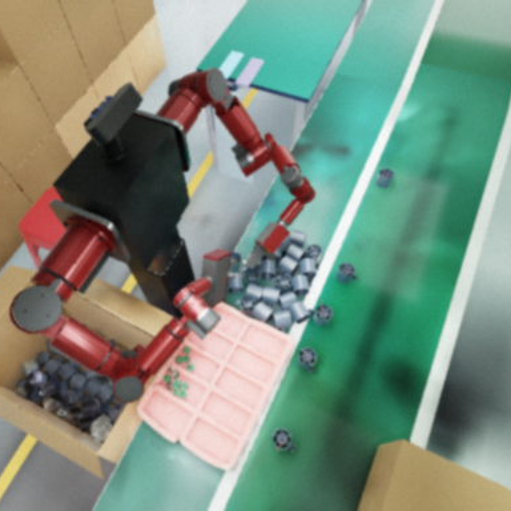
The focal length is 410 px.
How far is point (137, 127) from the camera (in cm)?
106.6
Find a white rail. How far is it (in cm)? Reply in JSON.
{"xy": [371, 164], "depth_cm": 164.3}
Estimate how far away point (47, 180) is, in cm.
244.2
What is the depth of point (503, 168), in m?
1.581
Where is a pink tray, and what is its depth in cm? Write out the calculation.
Pixel: (238, 357)
Opposite edges: (181, 444), (248, 317)
Span in pixels = sqrt((248 - 181)^2 + (444 - 317)^2) = 144 px
Real span ≈ 42.7 cm
Distance = focal length * real span / span in pixels = 410 * 42.7 / 144 = 121.6 cm
